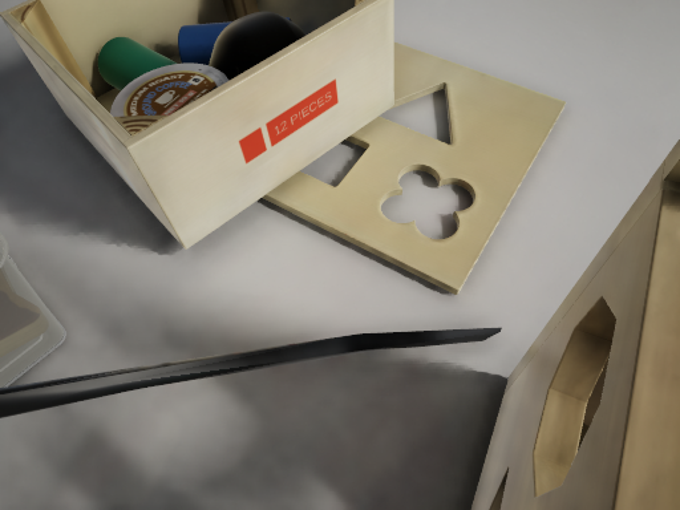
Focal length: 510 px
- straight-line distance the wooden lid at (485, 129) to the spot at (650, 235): 18.9 cm
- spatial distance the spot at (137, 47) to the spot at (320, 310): 17.3 cm
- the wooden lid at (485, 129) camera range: 26.6 cm
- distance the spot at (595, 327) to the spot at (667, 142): 19.9 cm
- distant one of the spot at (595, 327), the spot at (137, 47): The spot at (137, 47)
